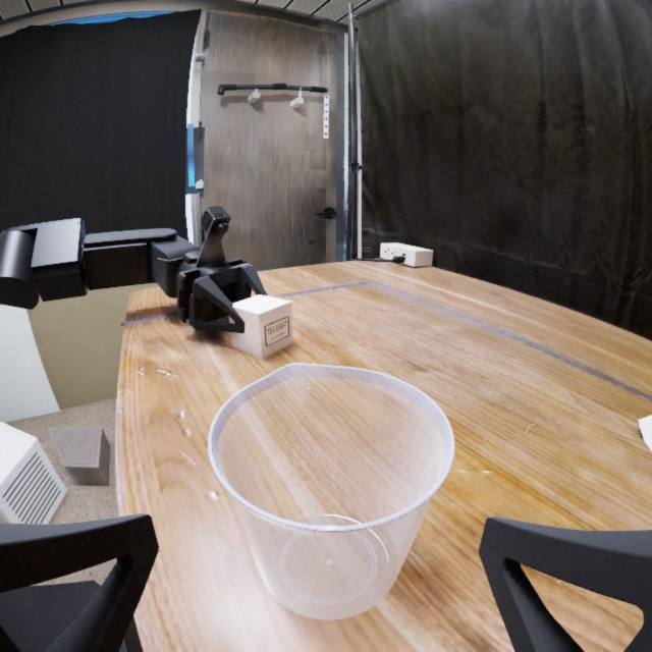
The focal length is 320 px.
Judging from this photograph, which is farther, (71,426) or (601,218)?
(71,426)

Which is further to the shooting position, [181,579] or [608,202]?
[608,202]

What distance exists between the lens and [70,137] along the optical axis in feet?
3.586

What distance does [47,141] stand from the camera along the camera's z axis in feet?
3.337

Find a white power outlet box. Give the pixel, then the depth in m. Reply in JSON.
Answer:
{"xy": [409, 253], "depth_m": 0.795}

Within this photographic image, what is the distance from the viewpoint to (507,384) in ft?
0.930

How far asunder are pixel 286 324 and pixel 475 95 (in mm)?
684

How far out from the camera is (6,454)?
0.709m

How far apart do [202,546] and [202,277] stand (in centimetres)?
28.3

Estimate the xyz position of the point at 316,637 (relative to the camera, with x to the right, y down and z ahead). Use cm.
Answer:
(-0.4, 13.4, 9.3)

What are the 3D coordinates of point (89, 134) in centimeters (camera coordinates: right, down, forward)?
(-123.8, -99.8, 115.0)

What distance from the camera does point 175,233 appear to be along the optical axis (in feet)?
1.460

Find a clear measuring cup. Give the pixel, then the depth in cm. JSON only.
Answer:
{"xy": [315, 503], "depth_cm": 15.8}

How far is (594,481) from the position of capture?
0.154m

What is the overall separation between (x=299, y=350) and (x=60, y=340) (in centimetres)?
177.8

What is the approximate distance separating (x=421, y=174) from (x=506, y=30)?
0.461m

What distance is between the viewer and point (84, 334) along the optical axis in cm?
144.9

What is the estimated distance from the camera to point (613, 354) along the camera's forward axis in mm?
332

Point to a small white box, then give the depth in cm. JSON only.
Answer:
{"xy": [265, 334], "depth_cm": 33.2}

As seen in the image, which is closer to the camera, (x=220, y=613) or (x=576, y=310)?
(x=220, y=613)
